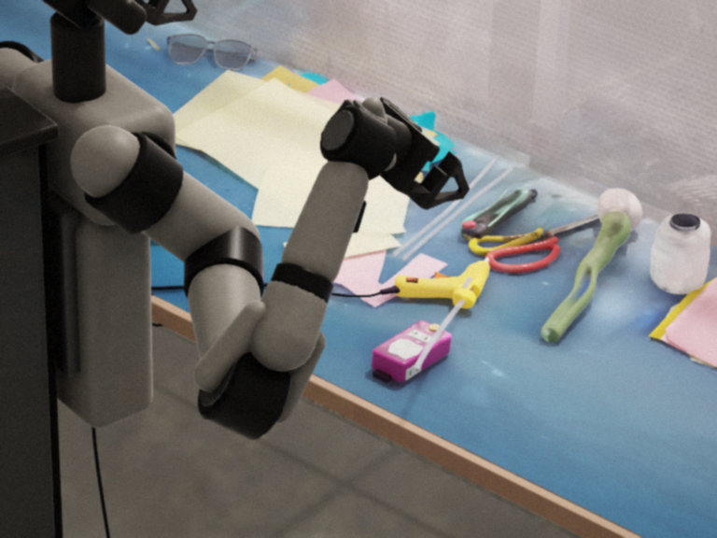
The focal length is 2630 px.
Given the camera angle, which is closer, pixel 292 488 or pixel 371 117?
pixel 371 117

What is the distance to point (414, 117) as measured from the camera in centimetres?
383.8

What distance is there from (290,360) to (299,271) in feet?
0.300

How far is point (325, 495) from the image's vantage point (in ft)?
14.185

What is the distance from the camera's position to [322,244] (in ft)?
8.857

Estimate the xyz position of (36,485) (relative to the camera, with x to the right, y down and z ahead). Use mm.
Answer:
(-380, 256, 3109)

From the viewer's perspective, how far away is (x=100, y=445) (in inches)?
174.08

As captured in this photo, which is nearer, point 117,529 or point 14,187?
point 14,187

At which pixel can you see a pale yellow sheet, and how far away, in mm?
[276,108], 3853 mm

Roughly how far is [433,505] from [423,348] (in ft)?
3.430

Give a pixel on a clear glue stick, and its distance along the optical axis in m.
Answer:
(428, 238), 3.574 m

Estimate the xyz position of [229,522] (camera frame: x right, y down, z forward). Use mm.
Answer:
(-209, 410, 4256)

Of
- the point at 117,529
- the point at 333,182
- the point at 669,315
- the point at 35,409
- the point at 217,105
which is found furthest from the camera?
the point at 117,529

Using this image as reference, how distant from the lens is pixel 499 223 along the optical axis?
3604 mm

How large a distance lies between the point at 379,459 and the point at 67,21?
1672 mm

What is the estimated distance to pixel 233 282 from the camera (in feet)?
9.314

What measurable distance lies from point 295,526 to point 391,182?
1464 millimetres

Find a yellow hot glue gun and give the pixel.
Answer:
[448,284]

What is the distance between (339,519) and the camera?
14.010 ft

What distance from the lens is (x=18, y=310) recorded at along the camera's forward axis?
296.6 cm

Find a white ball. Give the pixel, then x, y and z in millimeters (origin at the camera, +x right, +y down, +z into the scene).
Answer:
(625, 215), at (363, -73, 3567)
